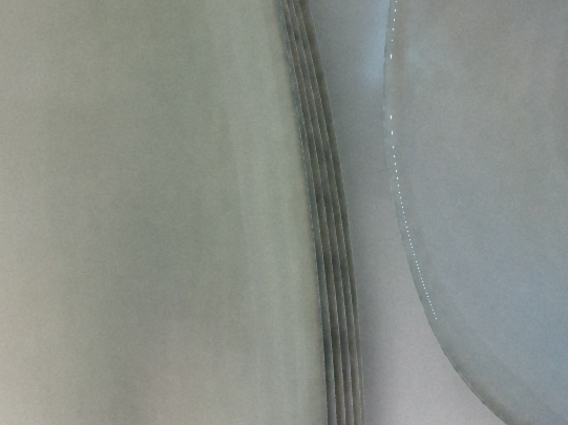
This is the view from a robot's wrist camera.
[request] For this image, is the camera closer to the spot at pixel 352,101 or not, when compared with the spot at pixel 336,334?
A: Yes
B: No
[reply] B
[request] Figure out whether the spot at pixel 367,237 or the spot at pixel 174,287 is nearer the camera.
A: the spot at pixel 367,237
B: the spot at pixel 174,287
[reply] B
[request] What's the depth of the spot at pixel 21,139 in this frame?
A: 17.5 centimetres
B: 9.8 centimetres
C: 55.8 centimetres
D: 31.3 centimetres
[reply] A
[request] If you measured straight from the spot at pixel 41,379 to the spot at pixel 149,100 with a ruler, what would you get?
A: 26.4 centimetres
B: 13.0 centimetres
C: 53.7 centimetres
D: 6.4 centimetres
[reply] D
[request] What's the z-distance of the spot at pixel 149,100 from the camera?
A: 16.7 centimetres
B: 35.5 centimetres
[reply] A
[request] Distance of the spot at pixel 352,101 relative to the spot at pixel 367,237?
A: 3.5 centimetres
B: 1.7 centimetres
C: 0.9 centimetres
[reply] A
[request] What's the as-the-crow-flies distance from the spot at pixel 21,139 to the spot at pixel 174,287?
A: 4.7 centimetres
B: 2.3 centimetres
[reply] A
